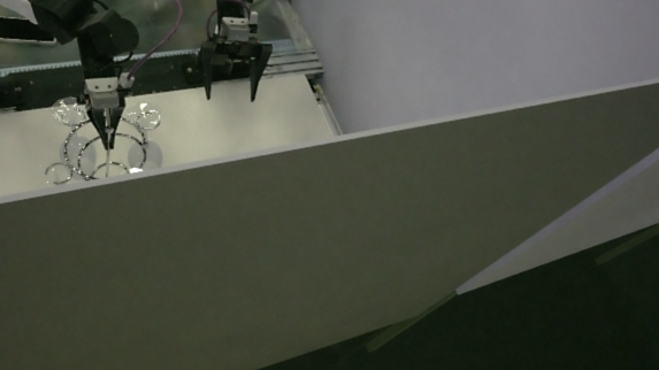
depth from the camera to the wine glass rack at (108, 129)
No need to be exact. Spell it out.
One hundred three centimetres.
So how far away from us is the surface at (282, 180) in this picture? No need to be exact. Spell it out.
Forty-eight centimetres.
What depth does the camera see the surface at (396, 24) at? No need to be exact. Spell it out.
One hundred forty centimetres.
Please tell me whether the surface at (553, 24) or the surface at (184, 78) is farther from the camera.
The surface at (184, 78).
